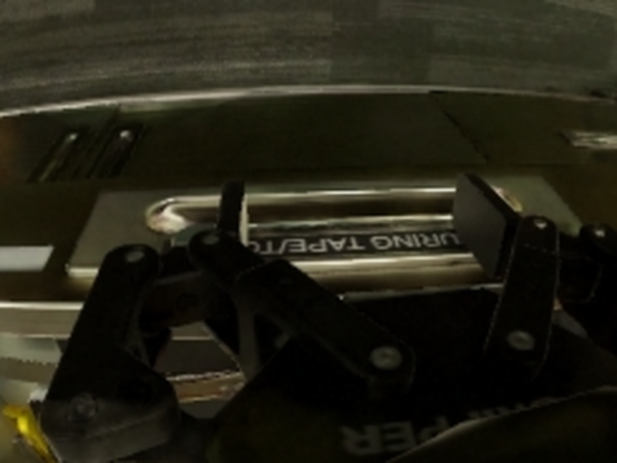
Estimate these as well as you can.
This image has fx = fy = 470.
From where the picture was taken, point (84, 386) is about 7 centimeters away.
Of point (237, 189) and point (200, 315), the more distant from the viewpoint is point (237, 189).
The depth at point (467, 16) is 93 centimeters.
The distance from the camera to point (512, 401) is 7 centimeters.
Of point (462, 366) and point (16, 129), the one sitting further away is point (16, 129).
As the crow flies, point (16, 129) to point (200, 315) is 79 centimeters.
